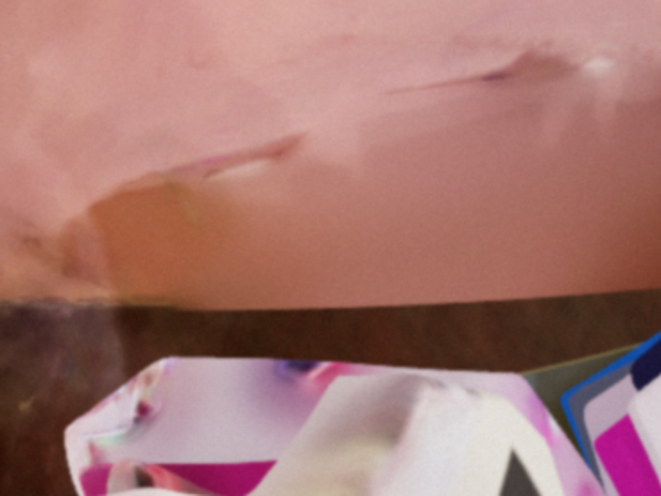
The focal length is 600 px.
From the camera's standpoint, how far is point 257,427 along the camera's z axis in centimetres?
32.0

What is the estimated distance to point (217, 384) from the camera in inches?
13.10

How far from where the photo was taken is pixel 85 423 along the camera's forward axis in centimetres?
31.7

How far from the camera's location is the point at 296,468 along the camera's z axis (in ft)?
0.477

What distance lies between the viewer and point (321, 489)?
13.0 cm

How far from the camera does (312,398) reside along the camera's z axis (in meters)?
0.327

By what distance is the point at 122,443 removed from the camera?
0.311 meters

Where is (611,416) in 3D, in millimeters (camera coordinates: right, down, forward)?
(154, 91, 293)

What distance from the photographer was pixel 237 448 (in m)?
0.315

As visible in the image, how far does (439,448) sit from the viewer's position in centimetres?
13.9
